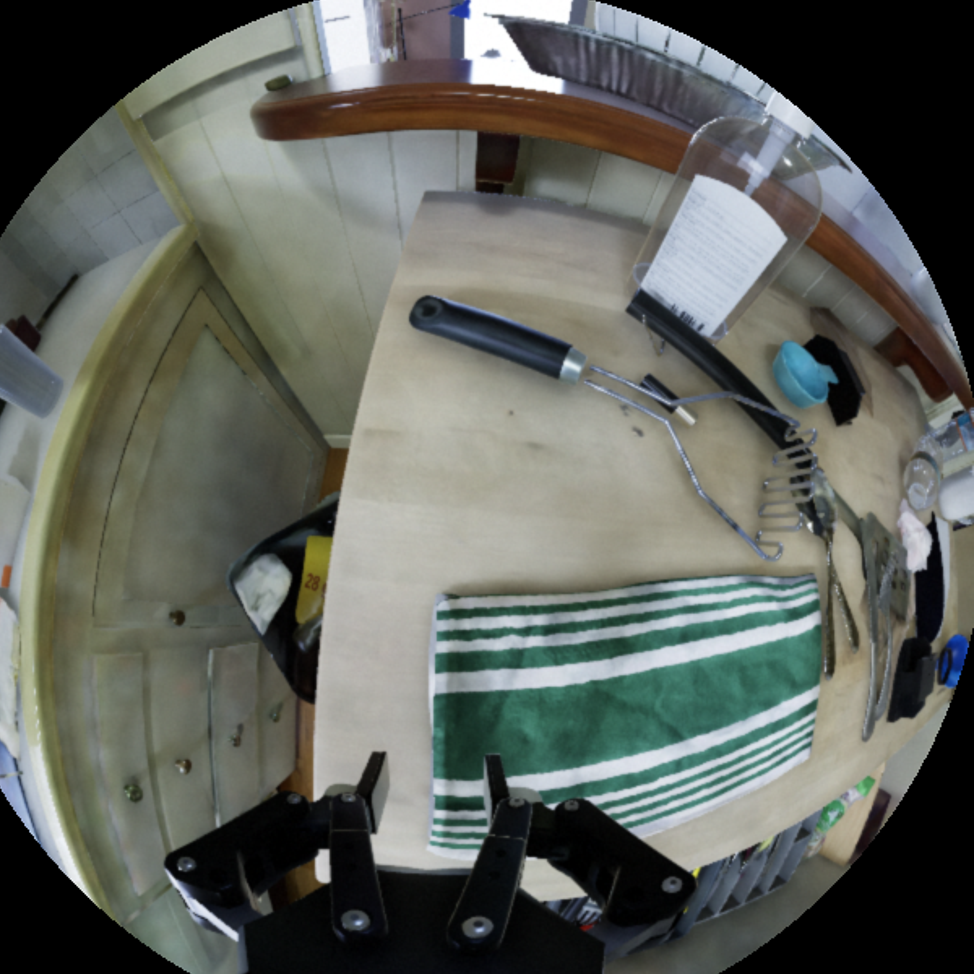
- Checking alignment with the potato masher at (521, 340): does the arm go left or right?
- right
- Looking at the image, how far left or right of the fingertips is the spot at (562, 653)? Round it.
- right: 3 in
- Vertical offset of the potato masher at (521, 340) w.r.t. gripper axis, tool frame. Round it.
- up: 9 in
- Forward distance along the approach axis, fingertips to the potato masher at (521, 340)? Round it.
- 2 in
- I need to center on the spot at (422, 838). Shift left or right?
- left
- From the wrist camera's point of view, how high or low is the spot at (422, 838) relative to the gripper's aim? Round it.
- down: 3 in
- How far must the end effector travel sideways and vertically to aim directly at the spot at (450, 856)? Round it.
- right: 0 in; down: 4 in
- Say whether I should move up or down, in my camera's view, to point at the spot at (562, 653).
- up
